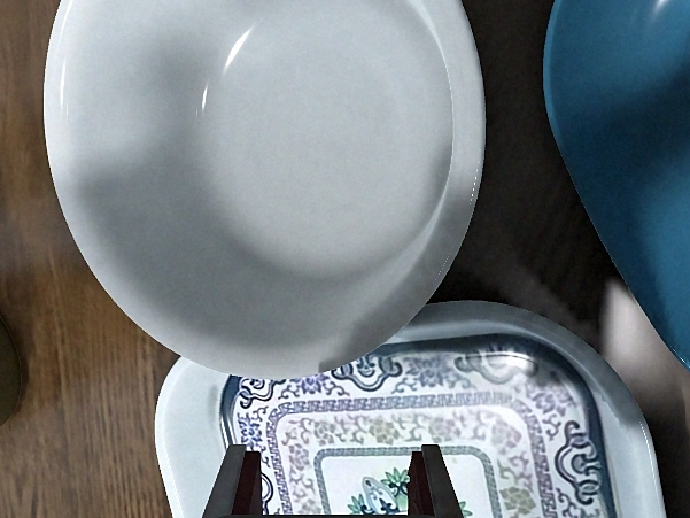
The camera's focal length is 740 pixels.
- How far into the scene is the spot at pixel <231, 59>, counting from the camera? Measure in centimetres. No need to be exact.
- 22 centimetres
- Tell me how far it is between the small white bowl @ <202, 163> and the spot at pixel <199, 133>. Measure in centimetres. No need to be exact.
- 1 centimetre
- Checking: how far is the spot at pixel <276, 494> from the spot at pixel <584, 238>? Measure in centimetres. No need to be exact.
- 13 centimetres
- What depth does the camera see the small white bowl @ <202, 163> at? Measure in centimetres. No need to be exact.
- 23 centimetres
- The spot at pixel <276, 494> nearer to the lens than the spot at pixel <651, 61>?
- no
